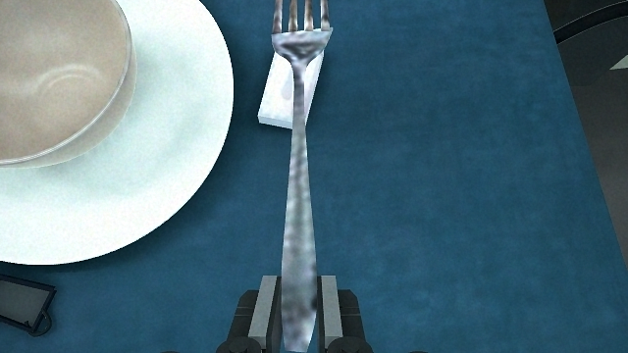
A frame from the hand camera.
> Taking the silver fork at x=305, y=46 as the closer one, how much farther is the small dark-framed wedge at x=29, y=312?
0.061 m
> What distance separates the spot at pixel x=263, y=322 from the camera?
0.130 m
> Camera-to-spot at pixel x=269, y=252 range?
0.263 m
